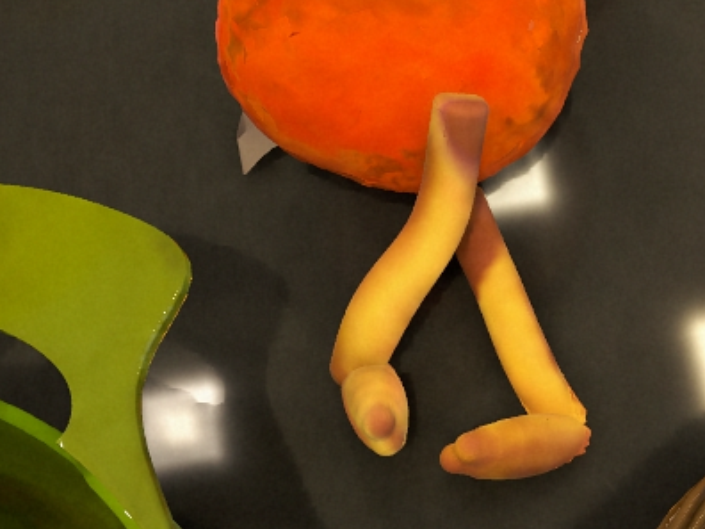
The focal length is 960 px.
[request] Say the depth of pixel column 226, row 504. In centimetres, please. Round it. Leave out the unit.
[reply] 24
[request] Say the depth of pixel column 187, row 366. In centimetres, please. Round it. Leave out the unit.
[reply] 26
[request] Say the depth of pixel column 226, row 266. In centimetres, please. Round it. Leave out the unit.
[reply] 27
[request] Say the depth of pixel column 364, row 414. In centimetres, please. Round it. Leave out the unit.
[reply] 21
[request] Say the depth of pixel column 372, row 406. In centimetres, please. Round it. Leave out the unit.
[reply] 21
